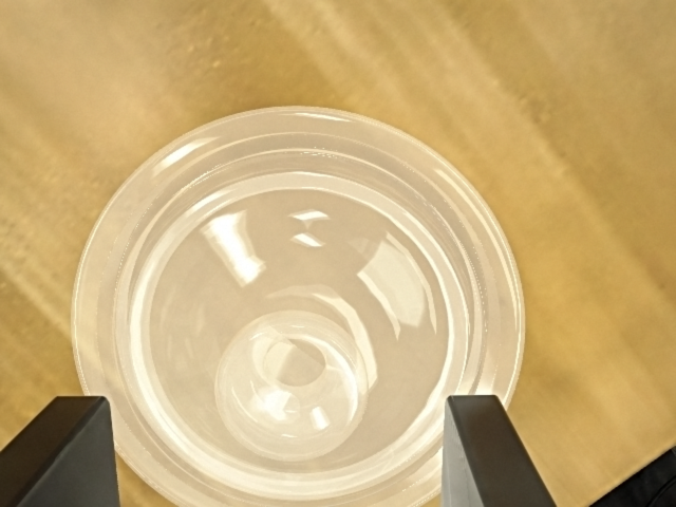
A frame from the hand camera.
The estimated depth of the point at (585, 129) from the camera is 12.6 cm.
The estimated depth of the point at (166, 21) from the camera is 12.1 cm.
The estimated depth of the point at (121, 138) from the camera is 12.6 cm.
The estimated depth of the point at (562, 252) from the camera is 13.2 cm.
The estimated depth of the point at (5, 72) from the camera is 12.3 cm.
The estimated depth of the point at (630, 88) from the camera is 12.5 cm.
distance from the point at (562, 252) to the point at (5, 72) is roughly 12.4 cm
